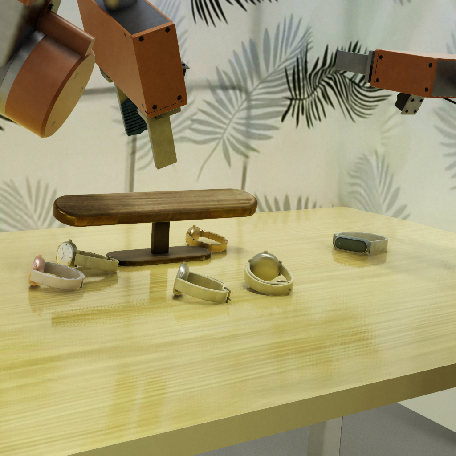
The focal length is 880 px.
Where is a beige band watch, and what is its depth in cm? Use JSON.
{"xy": [262, 270], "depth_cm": 95.1}
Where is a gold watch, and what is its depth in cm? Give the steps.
Pixel: (191, 238)
Opposite edges: (186, 232), (226, 248)
Apparent size = sqrt((226 - 186)**2 + (248 - 232)**2) = 43 px
Physical size ~ 5.6 cm
Depth = focal length * physical size / apparent size = 880 * 5.6 / 43 = 114.6 cm
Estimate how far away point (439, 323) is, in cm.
84.3
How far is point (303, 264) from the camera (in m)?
1.049
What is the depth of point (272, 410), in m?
0.627
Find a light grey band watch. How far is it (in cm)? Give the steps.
Pixel: (353, 240)
Opposite edges: (333, 240), (387, 245)
Apparent size = sqrt((387 - 333)**2 + (245 - 240)**2) = 54 px
Physical size ~ 7.1 cm
Depth = focal length * physical size / apparent size = 880 * 7.1 / 54 = 115.7 cm
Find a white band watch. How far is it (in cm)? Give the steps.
Pixel: (71, 275)
Opposite edges: (31, 268), (82, 285)
Apparent size = sqrt((82 - 31)**2 + (285 - 268)**2) = 54 px
Physical size ~ 5.4 cm
Depth = focal length * physical size / apparent size = 880 * 5.4 / 54 = 88.0 cm
